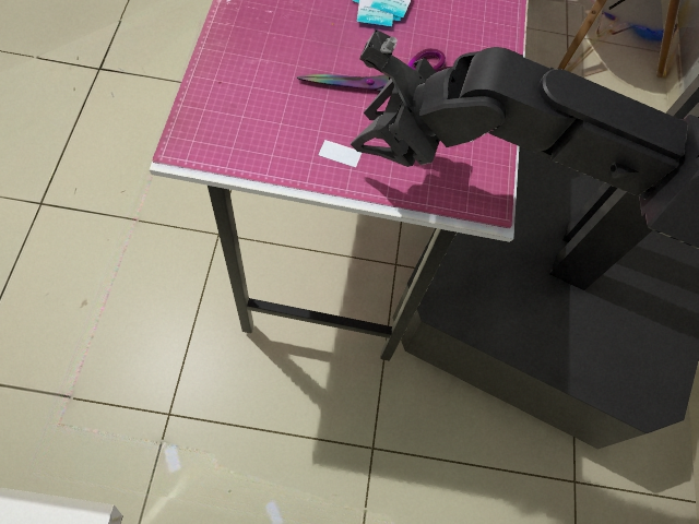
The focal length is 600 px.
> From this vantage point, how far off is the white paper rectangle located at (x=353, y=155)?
It's roughly 76.3 cm from the lens.
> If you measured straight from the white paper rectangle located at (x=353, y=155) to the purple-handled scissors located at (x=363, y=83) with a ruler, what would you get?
Around 11.2 cm, point to point.
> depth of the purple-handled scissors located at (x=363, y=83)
80.4 cm from the camera.
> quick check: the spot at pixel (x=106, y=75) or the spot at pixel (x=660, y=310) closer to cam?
the spot at pixel (x=660, y=310)
